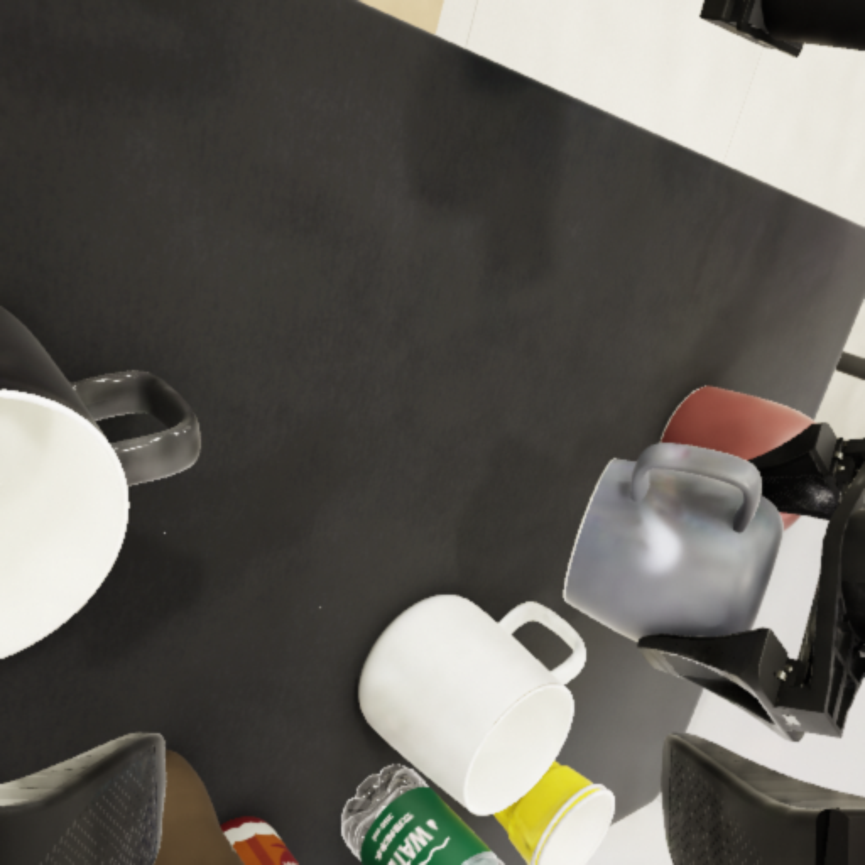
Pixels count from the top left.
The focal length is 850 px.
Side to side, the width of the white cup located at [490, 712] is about 12.2 cm.
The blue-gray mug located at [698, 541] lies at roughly 38.8 cm from the camera.
